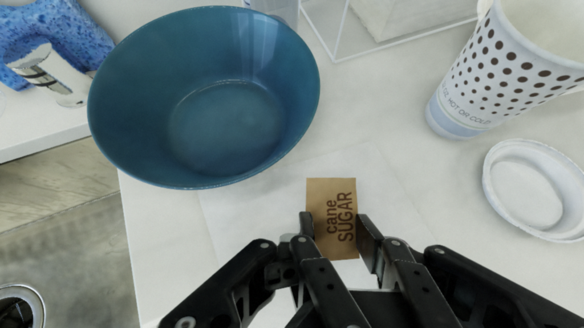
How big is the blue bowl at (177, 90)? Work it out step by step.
Actual span ≈ 17.6 cm
Opposite edges: (89, 126), (318, 69)
Apparent span = √((318 - 89)² + (126 - 69)²) = 236 px
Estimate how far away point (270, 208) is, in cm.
21.0
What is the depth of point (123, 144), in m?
0.18
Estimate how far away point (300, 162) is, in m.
0.23
